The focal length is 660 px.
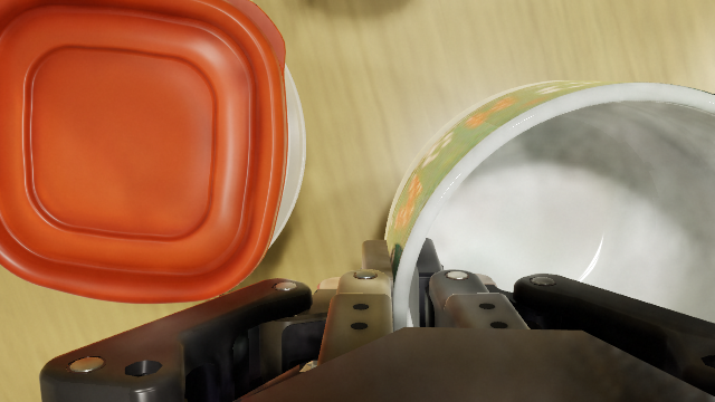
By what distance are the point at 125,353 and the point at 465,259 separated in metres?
0.165

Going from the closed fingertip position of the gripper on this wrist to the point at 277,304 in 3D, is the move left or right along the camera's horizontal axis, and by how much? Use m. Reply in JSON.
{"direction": "left", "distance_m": 0.029}

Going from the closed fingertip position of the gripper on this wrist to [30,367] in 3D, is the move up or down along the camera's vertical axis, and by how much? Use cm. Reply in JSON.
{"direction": "down", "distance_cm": 6.3}

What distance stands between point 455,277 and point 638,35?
20.3cm

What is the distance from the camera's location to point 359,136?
30.8cm

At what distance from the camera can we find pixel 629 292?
0.252m

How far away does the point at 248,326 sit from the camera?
132 millimetres

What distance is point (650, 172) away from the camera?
239 millimetres

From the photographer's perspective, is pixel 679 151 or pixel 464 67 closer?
pixel 679 151

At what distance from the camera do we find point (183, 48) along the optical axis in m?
0.223

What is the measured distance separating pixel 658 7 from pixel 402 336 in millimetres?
285

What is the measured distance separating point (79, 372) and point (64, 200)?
148 millimetres

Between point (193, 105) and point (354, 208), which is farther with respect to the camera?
point (354, 208)

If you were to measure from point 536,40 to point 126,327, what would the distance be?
0.241 m

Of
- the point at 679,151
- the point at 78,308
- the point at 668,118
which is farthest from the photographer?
the point at 78,308

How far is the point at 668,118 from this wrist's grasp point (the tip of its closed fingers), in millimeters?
94

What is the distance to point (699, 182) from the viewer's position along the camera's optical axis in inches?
8.70

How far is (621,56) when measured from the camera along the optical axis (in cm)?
29.9

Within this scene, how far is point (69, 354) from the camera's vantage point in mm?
111

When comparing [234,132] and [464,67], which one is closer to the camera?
[234,132]

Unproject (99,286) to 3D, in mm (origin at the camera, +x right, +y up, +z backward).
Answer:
(-93, -31, -239)

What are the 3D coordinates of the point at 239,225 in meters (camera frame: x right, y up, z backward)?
(-0.043, -0.009, -0.239)

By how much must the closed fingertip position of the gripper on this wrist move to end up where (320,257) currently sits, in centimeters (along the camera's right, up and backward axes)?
(-3.1, -0.6, -12.3)

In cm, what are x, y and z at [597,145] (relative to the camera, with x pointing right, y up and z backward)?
(8.8, 2.0, -24.2)

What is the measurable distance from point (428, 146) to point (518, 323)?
0.338 feet

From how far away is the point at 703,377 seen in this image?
103 mm

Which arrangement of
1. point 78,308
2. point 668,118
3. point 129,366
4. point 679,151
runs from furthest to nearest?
point 78,308 → point 679,151 → point 668,118 → point 129,366
